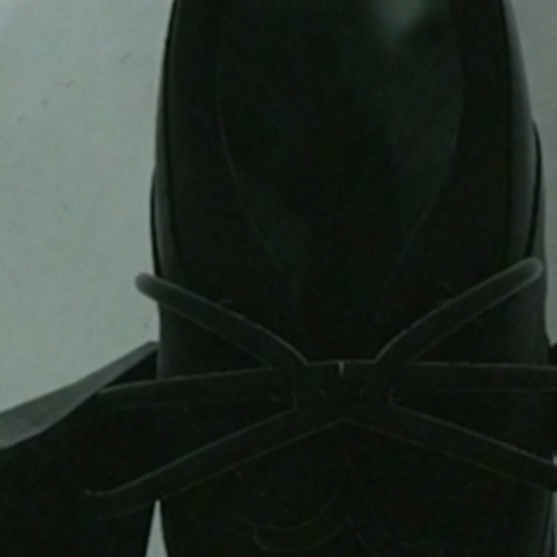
> What's the camera depth reading for the black shoe at (384, 74)? (in cm) No need to be exact. Just the number.
17
> Give me the range from the camera to point (60, 312). (in cm) No need to be exact. Just the number.
32
> Point (262, 446) further away than point (509, 29)?
no
